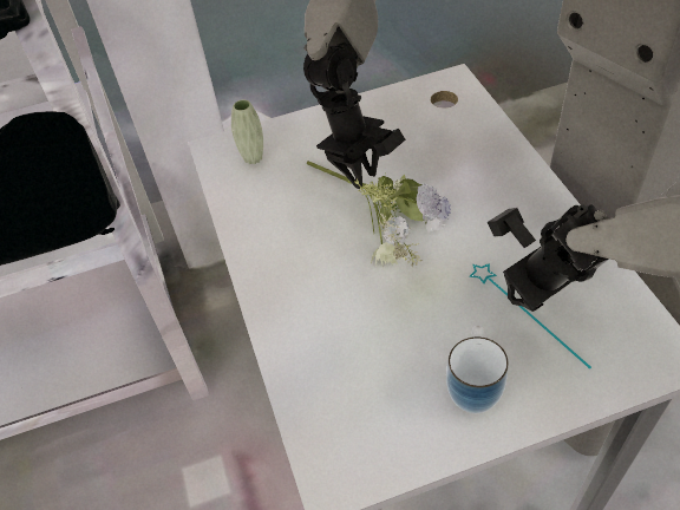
Query: i need the depth for pixel [41, 117]
Use meters. Reply in plain English.
Result: 1.110 metres, roughly.
Query: What distance is the artificial flower bouquet @ [423, 202] from the camera at? Use meters. Reply in plain English.
Result: The artificial flower bouquet @ [423, 202] sits about 1.143 metres away.
Query: Which is closest to the camera between the blue mug @ [476, 378] and the pale green vase @ [254, 141]? Reply in plain English.
Result: Pretty sure it's the blue mug.
